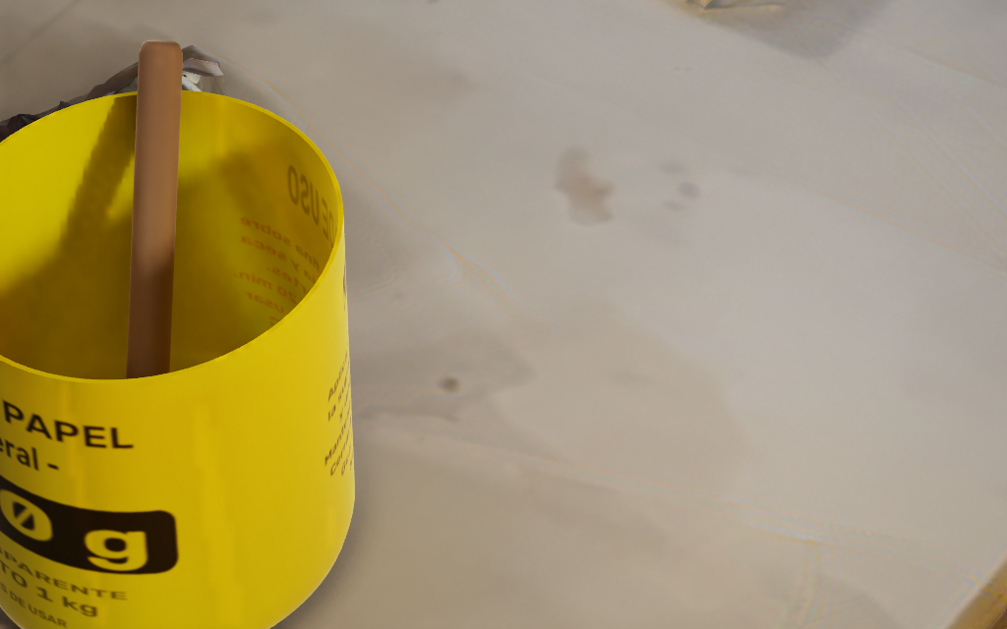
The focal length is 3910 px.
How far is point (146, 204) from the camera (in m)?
0.986
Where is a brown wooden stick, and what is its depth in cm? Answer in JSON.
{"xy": [156, 59], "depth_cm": 97.9}
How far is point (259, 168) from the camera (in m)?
1.003
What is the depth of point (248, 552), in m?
0.983
